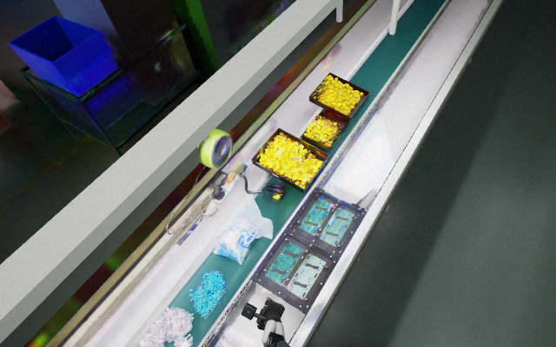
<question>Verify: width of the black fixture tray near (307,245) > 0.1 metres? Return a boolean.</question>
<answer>true</answer>
